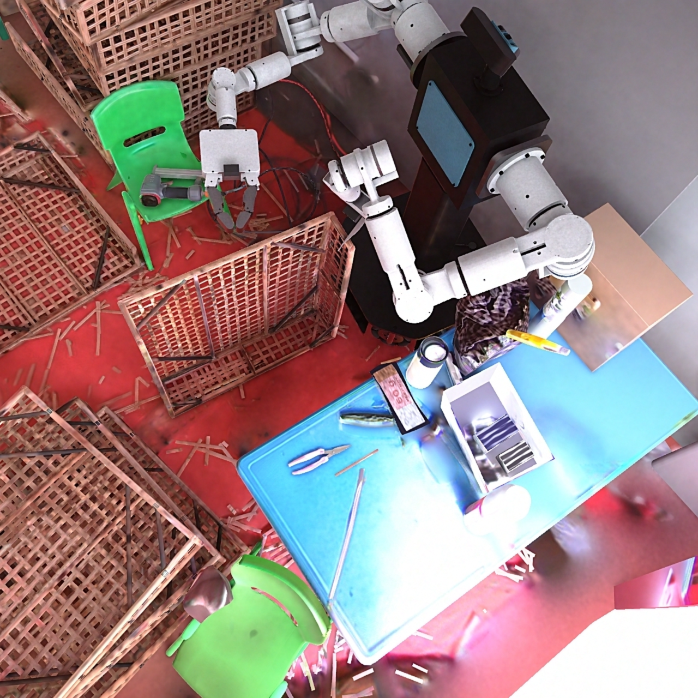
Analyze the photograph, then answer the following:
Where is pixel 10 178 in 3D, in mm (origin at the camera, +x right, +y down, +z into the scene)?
(-1277, -645, 2581)

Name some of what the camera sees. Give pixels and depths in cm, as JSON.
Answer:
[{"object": "cylinder", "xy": [492, 505], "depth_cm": 157.5}, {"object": "green chair", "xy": [252, 643], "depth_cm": 185.4}]

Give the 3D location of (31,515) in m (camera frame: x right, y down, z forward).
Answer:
(-0.922, 0.484, 1.987)

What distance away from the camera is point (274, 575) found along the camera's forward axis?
1.672 m

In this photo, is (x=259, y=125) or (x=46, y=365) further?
(x=259, y=125)

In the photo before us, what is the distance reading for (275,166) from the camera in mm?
2749

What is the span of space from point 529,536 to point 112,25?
1797 mm

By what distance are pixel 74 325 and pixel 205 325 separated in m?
0.580

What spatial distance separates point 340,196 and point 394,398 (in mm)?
627

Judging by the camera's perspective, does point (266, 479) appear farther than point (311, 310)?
No

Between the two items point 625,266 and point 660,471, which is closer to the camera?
point 625,266

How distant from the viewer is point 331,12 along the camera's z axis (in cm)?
193.8

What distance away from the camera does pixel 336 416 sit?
1.877m

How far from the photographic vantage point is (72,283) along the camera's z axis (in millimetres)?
2447

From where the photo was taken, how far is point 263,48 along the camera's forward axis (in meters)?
2.973

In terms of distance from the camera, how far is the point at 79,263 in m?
2.481

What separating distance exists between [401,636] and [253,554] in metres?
0.609

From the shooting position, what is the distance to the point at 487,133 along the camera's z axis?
5.019 feet
